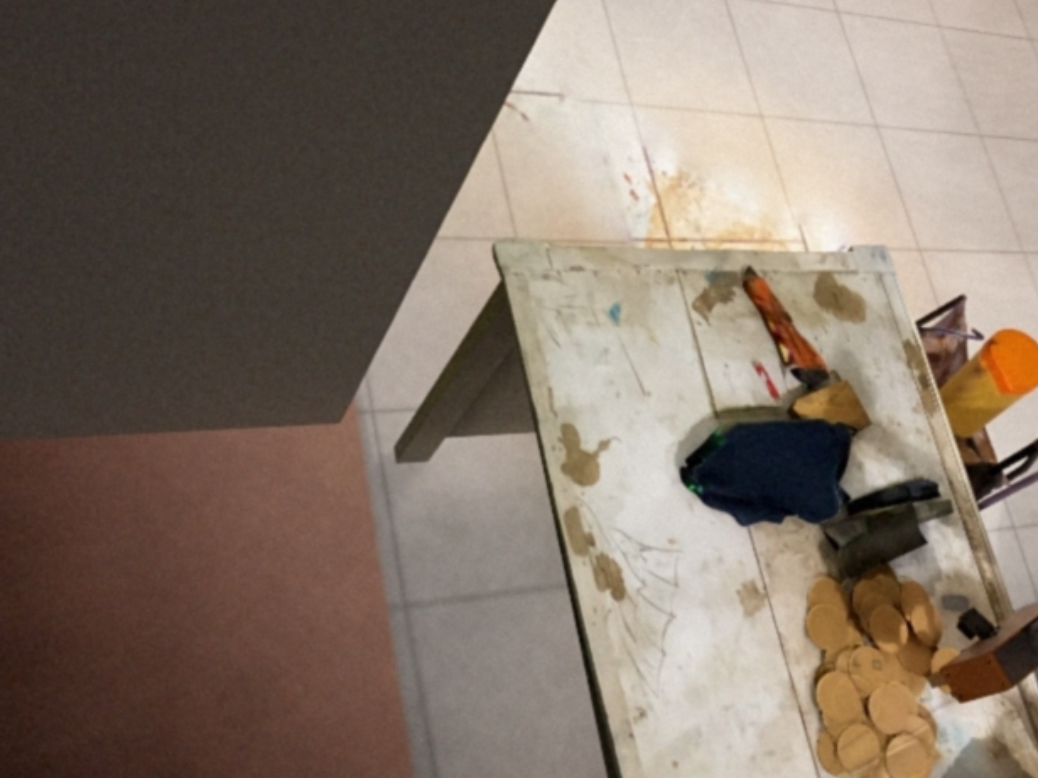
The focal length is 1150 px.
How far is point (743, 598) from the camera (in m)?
1.336
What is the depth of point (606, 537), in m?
1.290
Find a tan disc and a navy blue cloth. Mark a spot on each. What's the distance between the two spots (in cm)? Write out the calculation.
Tan disc: at (829, 696), depth: about 132.2 cm
Navy blue cloth: at (797, 459), depth: about 140.6 cm
Offset in the image plane: about 27.1 cm
Depth offset = 140.6 - 132.2 = 8.4 cm
Total distance = sqrt(offset in the image plane^2 + depth offset^2) = sqrt(27.1^2 + 8.4^2) = 28.4 cm
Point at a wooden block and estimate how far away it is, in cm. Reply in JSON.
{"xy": [853, 414], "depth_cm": 149.0}
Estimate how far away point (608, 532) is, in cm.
129.4
